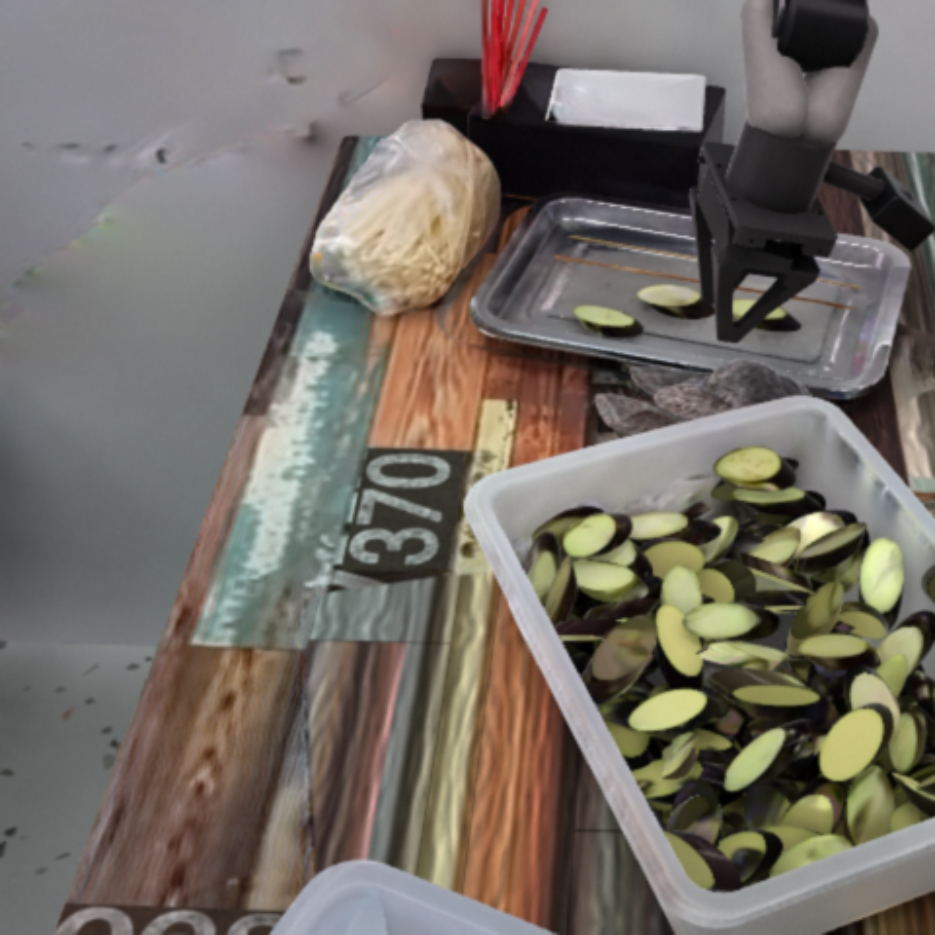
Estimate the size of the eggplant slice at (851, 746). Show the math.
Real size ≈ 4.9 cm
Edges: (824, 774), (888, 709)
Size in the image = √((888 − 824)² + (774 − 709)²) = 91 px
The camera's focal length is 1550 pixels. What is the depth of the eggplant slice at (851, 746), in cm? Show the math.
Depth = focal length × real size ÷ size in the image = 1550 × 4.9 ÷ 91 = 83.5 cm
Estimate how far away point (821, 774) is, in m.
0.80
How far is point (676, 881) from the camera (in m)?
0.69
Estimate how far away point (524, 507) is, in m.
0.90
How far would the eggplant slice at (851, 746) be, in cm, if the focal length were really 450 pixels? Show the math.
Depth = focal length × real size ÷ size in the image = 450 × 4.9 ÷ 91 = 24.2 cm
